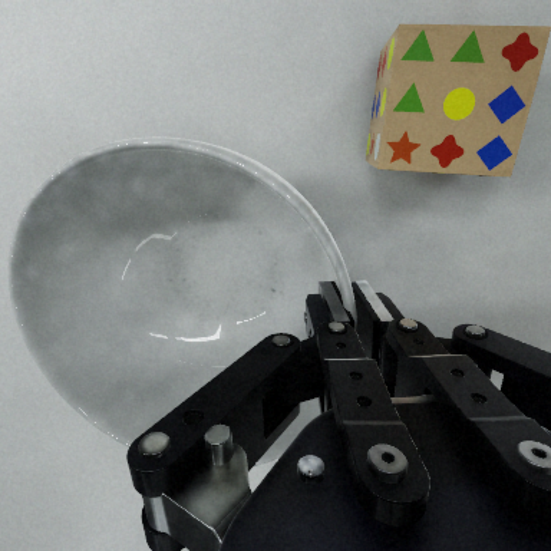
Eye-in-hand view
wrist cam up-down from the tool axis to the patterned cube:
9.0 cm up
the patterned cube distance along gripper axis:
1.4 cm
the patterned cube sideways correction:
4.5 cm right
